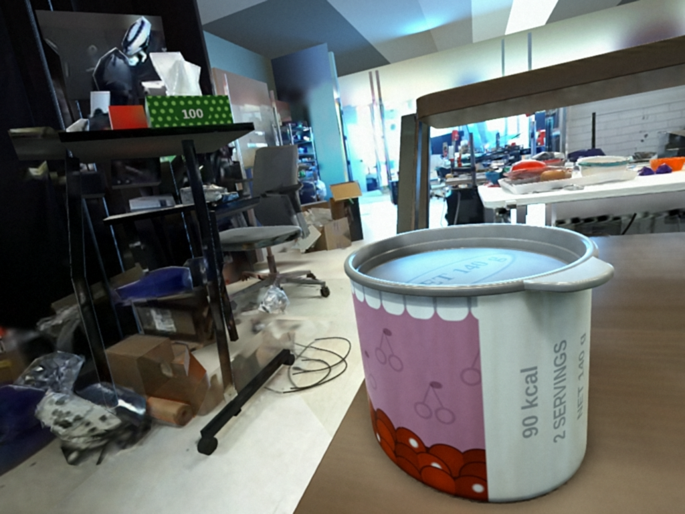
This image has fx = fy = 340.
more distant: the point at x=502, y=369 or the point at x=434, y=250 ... the point at x=434, y=250
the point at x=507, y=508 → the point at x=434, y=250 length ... 3 inches
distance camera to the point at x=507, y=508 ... 3 inches
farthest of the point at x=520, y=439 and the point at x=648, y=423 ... the point at x=648, y=423
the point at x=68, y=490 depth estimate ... 39 inches
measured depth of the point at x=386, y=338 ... 3 inches
